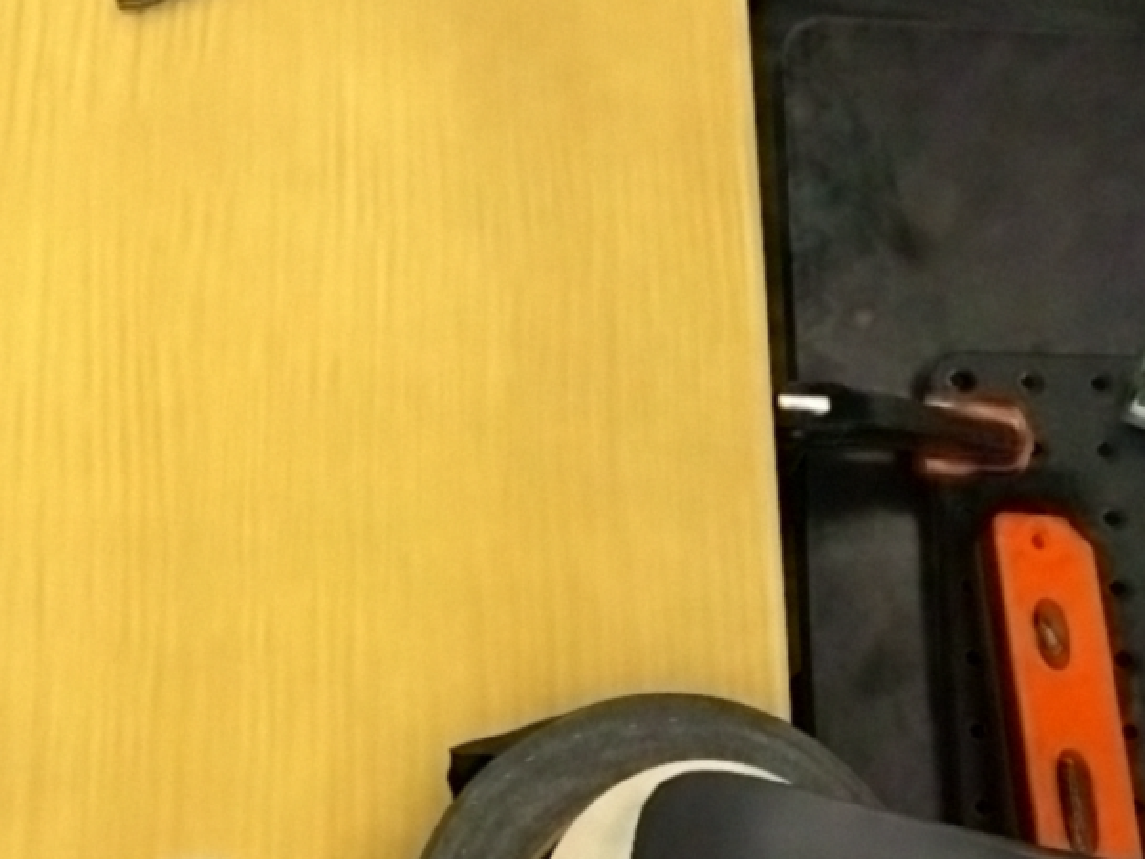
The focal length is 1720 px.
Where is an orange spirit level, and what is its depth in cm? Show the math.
Location: (1056, 802)
Edges: (988, 702), (1114, 682)
Size in the image = sqrt((1114 - 988)**2 + (702 - 682)**2) = 128 px
Actual size ~ 4.2 cm
Distance = focal length * actual size / size in the image = 1720 * 4.2 / 128 = 56.4 cm
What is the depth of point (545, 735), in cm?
40.7
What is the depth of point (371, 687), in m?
0.457
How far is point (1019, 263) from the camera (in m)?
0.648
